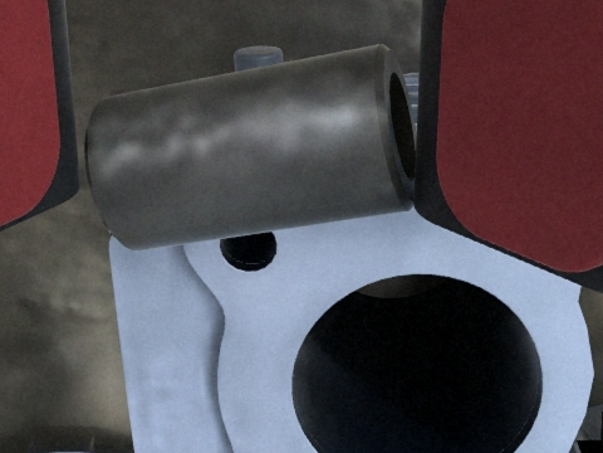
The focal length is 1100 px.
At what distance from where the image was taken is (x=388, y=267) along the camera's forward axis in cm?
21.2

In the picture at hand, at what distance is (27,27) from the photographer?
0.139 metres

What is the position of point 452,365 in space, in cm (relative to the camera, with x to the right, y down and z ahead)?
(3.8, 3.5, 27.6)

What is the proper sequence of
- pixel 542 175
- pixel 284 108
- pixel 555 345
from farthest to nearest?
pixel 555 345, pixel 284 108, pixel 542 175

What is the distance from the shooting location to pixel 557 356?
0.218 meters

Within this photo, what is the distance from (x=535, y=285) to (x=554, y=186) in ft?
0.297

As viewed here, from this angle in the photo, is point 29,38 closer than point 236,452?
Yes

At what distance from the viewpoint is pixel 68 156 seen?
0.155 metres

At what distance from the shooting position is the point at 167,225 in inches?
6.29

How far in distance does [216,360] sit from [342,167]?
0.282 ft

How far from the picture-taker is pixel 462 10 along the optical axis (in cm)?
13.1

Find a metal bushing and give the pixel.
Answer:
(209, 127)

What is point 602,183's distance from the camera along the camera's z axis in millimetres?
119

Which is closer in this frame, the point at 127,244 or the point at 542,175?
the point at 542,175

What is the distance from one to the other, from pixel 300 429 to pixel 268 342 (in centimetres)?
2.1

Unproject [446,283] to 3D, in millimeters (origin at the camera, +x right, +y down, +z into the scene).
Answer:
(42, 17, 317)

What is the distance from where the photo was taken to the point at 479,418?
0.812 ft
